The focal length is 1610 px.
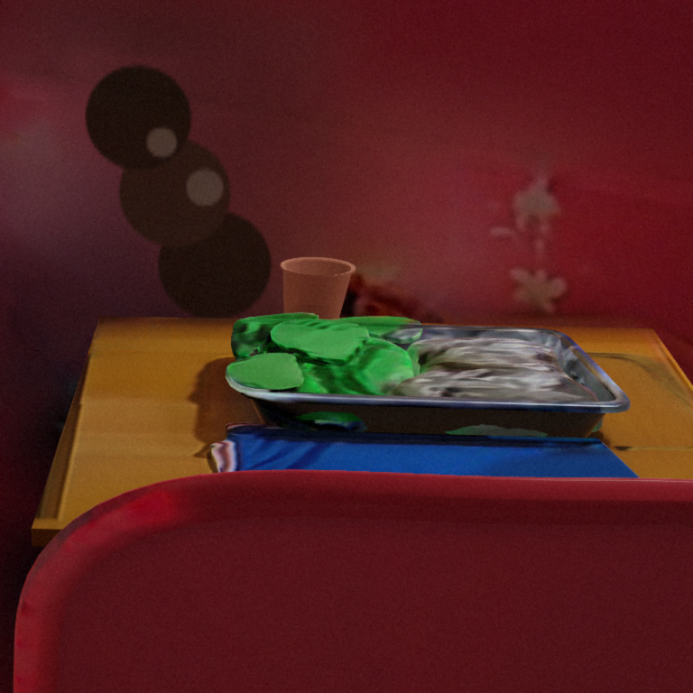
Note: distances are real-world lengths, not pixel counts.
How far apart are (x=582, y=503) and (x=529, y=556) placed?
1.86 inches

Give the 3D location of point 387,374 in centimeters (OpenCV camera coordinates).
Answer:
(3.9, 2.6, 150.8)

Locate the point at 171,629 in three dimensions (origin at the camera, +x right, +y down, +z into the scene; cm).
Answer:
(-8.9, 14.4, 82.1)

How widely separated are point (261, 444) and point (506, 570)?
0.64 metres

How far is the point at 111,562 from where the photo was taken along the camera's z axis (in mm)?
810

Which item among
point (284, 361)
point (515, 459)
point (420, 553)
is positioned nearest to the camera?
point (420, 553)

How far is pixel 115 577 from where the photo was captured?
815 millimetres

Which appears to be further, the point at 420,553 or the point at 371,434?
the point at 371,434

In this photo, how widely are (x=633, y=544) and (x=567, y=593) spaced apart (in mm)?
40

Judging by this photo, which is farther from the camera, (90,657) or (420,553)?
(90,657)

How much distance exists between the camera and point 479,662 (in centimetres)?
79.6

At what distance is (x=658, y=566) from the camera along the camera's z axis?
0.78 metres

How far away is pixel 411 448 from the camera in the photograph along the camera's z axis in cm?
139.4

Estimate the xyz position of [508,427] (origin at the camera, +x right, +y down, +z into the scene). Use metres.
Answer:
(0.145, 0.072, 1.439)

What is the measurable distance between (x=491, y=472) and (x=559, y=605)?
568 millimetres

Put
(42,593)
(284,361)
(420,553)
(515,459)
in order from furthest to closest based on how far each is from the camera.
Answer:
(284,361)
(515,459)
(42,593)
(420,553)

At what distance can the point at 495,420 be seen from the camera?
1.43m

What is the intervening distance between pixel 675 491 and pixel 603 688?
0.13 metres

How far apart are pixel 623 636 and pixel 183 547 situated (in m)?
0.22

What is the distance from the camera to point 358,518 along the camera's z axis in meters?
0.75

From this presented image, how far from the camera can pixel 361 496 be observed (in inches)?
28.82

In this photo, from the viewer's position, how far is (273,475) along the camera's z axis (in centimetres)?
74.2
